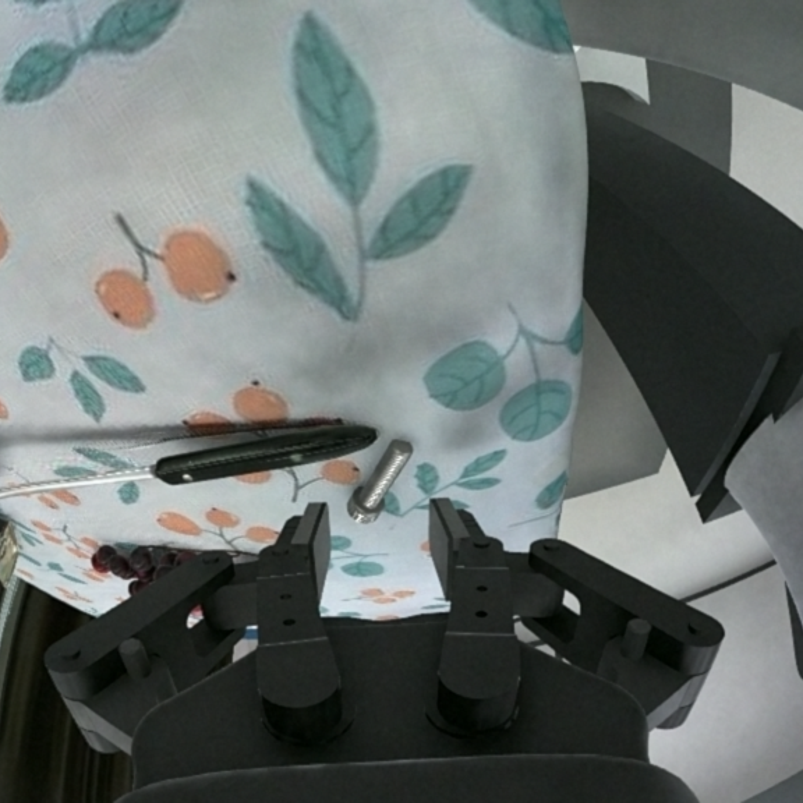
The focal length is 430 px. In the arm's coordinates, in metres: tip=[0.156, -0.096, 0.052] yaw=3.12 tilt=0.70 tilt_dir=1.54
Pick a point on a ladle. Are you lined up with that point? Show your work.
Ladle: pixel (227, 462)
Spot straight below the gripper: (376, 449)
Error right in the image ≈ -0.056 m
Error up in the image ≈ 0.013 m (as if seen from straight overhead; perspective puts the point's pixel below the landing spot)
Image right, in the arm's axes = (cos(yaw), sin(yaw)) = (cos(3.12), sin(3.12)) = (-1.000, 0.022)
Image up, in the arm's axes = (-sin(yaw), cos(yaw)) = (-0.022, -1.000)
Move = error right * image right + error up * image up = -0.056 * (-1.000, 0.022) + 0.013 * (-0.022, -1.000) = (0.056, -0.014) m
Target = tip + move = (0.156, -0.096) + (0.056, -0.014) = (0.212, -0.110) m
Length of the move = sqrt(0.056^2 + (-0.014)^2) = 0.058 m
Lined up (within 0.02 m)? 0.058 >= 0.02, so no
